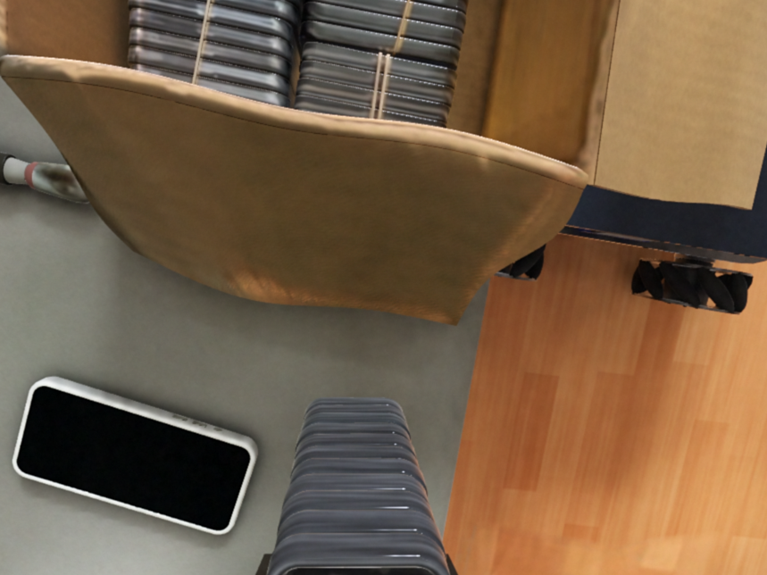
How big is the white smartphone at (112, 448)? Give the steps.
Actual size ≈ 16.9 cm
Endpoints: (22, 421), (246, 488)
Size in pixels = √((246 - 22)² + (488 - 421)²) = 234 px
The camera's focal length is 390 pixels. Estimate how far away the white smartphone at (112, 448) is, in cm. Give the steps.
Distance = focal length × actual size / size in pixels = 390 × 16.9 / 234 = 28.2 cm
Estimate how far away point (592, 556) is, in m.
0.79
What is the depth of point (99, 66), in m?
0.14
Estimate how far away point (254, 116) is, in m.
0.15
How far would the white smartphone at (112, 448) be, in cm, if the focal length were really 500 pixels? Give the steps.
Distance = focal length × actual size / size in pixels = 500 × 16.9 / 234 = 36.1 cm
